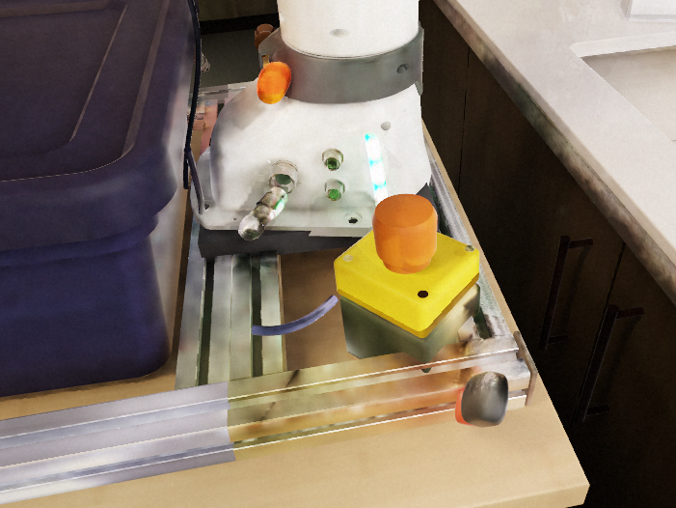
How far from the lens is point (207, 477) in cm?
41.8

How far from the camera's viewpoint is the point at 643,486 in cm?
61.3

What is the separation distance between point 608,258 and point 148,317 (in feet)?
1.43

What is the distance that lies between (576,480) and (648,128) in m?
0.36

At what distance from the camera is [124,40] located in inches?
19.86

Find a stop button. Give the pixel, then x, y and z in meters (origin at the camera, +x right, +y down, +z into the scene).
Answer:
(424, 296), at (0.056, 0.027, 0.401)

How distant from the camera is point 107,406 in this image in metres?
0.42

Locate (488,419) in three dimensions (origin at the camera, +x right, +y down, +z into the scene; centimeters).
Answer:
(8.5, 9.3, 35.3)

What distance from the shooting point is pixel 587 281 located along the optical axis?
0.66 meters

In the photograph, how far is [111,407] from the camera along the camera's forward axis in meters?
0.42

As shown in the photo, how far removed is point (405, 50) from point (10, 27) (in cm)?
35.9

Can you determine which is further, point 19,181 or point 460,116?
point 460,116

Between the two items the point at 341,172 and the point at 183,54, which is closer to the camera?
the point at 183,54

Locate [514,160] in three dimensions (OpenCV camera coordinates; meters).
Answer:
(0.235, -0.124, 0.816)

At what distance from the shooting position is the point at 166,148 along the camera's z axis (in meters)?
0.36

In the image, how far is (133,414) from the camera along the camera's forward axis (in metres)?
0.41

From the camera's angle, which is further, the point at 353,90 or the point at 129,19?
the point at 129,19

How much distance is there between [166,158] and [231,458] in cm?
20.2
